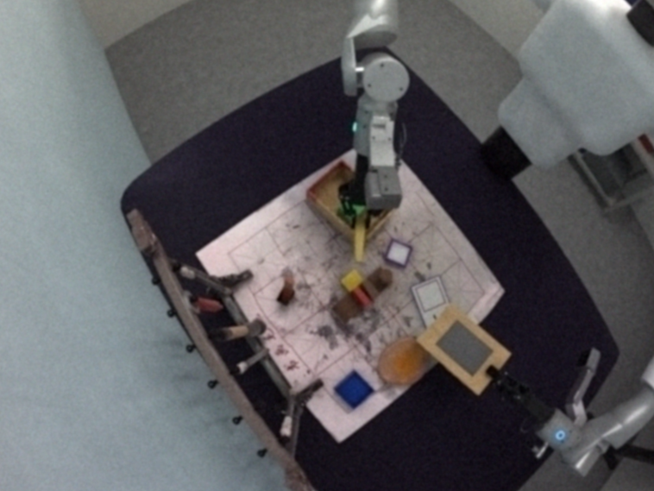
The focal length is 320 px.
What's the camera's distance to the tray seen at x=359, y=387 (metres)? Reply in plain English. In camera coordinates, the tray seen at x=359, y=387 has a depth of 0.60 metres.
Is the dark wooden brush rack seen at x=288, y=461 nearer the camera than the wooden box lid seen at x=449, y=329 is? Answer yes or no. Yes
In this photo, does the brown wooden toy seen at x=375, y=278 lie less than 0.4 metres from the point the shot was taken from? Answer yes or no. No
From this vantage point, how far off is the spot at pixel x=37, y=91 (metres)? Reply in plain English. The camera is separated from the spot at pixel x=37, y=91 by 0.42 metres.
